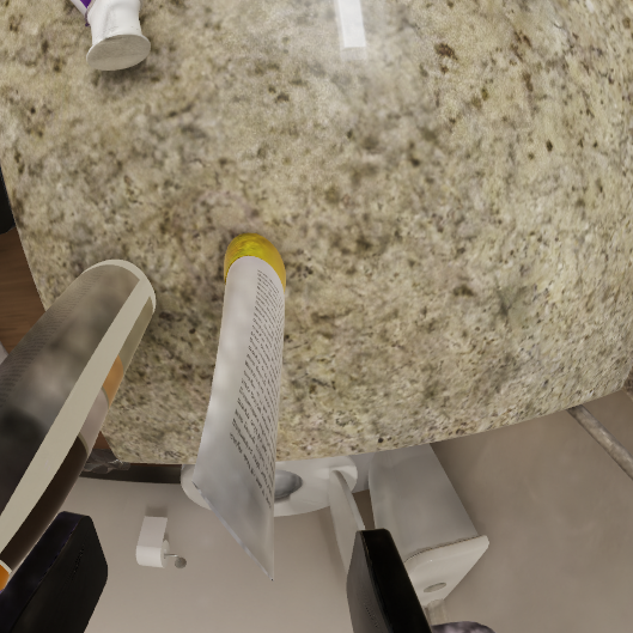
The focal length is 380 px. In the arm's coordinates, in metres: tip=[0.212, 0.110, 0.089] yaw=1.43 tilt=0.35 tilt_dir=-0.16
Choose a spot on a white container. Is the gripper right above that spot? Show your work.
White container: pixel (224, 475)
Going straight down, the gripper lands at: (229, 471)
Offset right in the picture ≈ 0.000 m
Offset up in the picture ≈ 0.011 m
Picture right, in the arm's axes = (cos(yaw), sin(yaw)) = (cos(1.43), sin(1.43)) = (0.140, 0.990)
Picture up, in the arm's axes = (-sin(yaw), cos(yaw)) = (-0.990, 0.140)
Move = offset right × picture right + offset up × picture up = 0.000 × (0.140, 0.990) + 0.011 × (-0.990, 0.140) = (-0.011, 0.002) m
New position = tip + move = (0.212, 0.110) + (-0.011, 0.002) = (0.201, 0.112) m
Length of the move = √((-0.011)² + 0.002²) = 0.011 m
Lined up (within 0.02 m)? 0.011 < 0.02, so yes
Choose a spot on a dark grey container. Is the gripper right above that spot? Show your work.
Dark grey container: pixel (41, 378)
Going straight down, the gripper lands at: (229, 471)
Offset right in the picture ≈ -0.074 m
Offset up in the picture ≈ 0.000 m
Picture right, in the arm's axes = (cos(yaw), sin(yaw)) = (cos(1.43), sin(1.43)) = (0.140, 0.990)
Picture up, in the arm's axes = (-sin(yaw), cos(yaw)) = (-0.990, 0.140)
Move = offset right × picture right + offset up × picture up = -0.074 × (0.140, 0.990) + 0.000 × (-0.990, 0.140) = (-0.010, -0.073) m
New position = tip + move = (0.212, 0.110) + (-0.010, -0.073) = (0.202, 0.037) m
Length of the move = √((-0.010)² + (-0.073)²) = 0.074 m
Lined up (within 0.02 m)? 0.074 ≥ 0.02, so no
